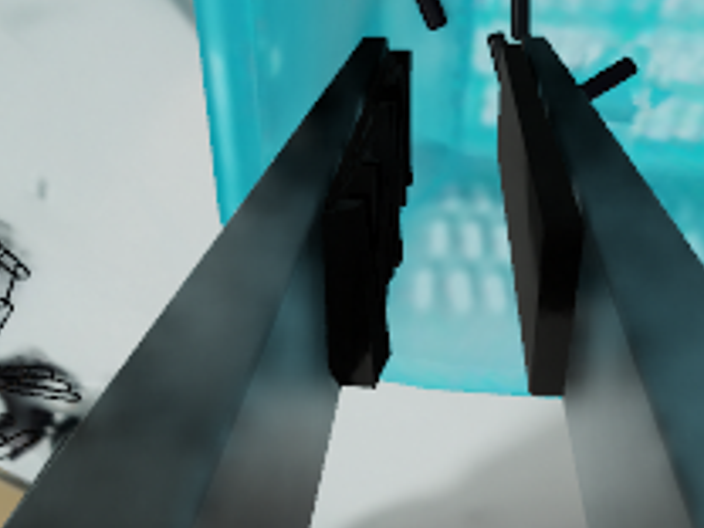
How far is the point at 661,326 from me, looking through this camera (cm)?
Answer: ~3.0 cm.
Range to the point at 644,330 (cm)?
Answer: ~3.0 cm.
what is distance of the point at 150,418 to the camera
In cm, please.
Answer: ~3.1 cm.
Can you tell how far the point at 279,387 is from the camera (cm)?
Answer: ~3.7 cm.
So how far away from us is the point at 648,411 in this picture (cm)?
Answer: ~2.8 cm.
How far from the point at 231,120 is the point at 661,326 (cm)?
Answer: ~8.7 cm.
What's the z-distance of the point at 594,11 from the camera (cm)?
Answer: ~13.0 cm.
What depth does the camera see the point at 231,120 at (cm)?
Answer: ~10.2 cm.
